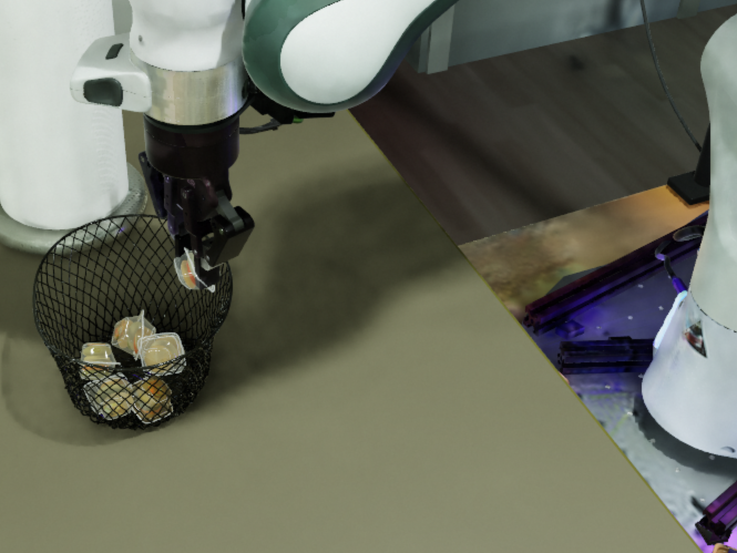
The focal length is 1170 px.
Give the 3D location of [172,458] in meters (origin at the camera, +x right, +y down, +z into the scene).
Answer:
(-0.168, 0.156, 1.001)

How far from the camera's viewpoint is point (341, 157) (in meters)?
1.345

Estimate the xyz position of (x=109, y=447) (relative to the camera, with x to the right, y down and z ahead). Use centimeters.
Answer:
(-22.4, 14.8, 100.5)

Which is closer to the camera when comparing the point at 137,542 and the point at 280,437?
the point at 137,542

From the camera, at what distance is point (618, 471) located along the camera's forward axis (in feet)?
3.355

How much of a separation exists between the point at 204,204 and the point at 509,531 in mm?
361

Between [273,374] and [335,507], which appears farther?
[273,374]

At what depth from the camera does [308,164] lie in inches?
52.43

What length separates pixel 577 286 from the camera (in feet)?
4.326

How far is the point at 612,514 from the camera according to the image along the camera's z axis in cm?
98.8

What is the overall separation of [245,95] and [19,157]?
367 millimetres

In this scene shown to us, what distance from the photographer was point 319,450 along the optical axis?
1.018 m

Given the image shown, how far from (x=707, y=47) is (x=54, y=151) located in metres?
0.609

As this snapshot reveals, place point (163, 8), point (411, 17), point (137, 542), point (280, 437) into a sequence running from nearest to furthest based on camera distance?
point (411, 17) → point (163, 8) → point (137, 542) → point (280, 437)

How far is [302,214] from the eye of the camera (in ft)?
4.143

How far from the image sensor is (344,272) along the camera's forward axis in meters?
1.196

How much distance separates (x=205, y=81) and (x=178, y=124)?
4.1cm

